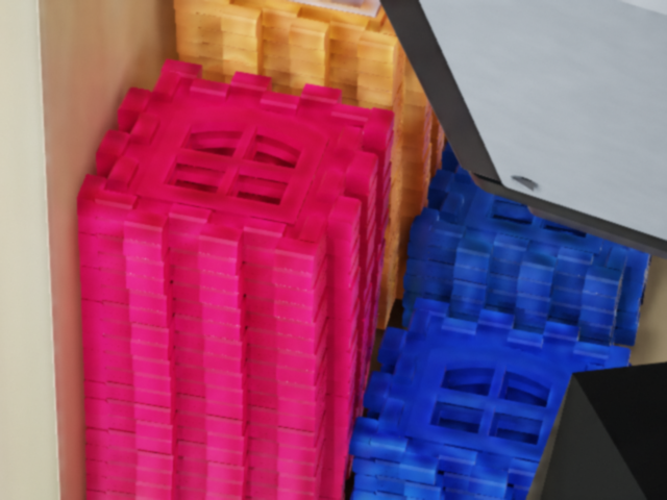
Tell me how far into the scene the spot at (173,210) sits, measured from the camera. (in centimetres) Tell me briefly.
The depth is 46.9 cm.

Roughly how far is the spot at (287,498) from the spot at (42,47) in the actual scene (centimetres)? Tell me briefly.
About 12.1 cm apart.

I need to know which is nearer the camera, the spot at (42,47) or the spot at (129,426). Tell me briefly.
The nearer one is the spot at (42,47).

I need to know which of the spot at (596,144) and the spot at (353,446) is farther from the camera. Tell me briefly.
The spot at (353,446).

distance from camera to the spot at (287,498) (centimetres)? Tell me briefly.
Looks like 50.4 cm.

